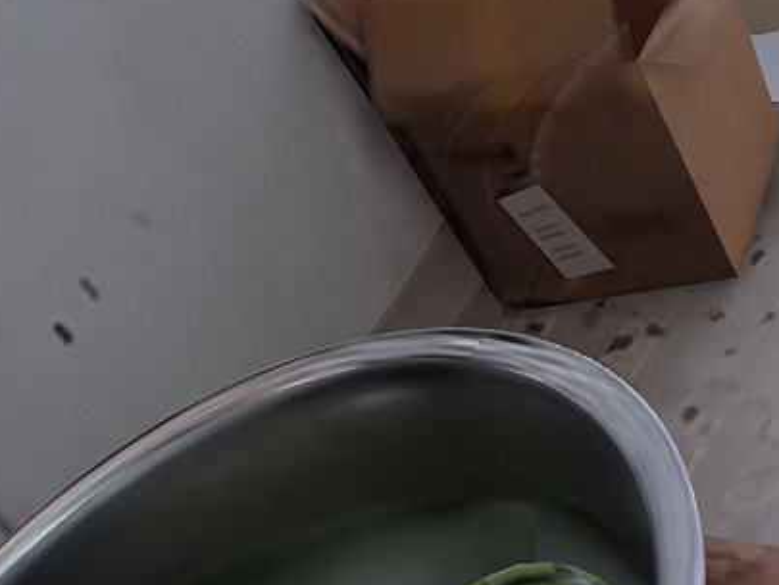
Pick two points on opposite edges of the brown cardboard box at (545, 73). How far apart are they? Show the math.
Real size ≈ 48.9 cm
Opposite edges: (346, 69), (765, 79)
Size in the image = √((765 - 346)² + (79 - 69)²) = 419 px
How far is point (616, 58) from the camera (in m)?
1.68
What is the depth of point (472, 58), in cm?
172.7
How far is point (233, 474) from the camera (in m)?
0.54
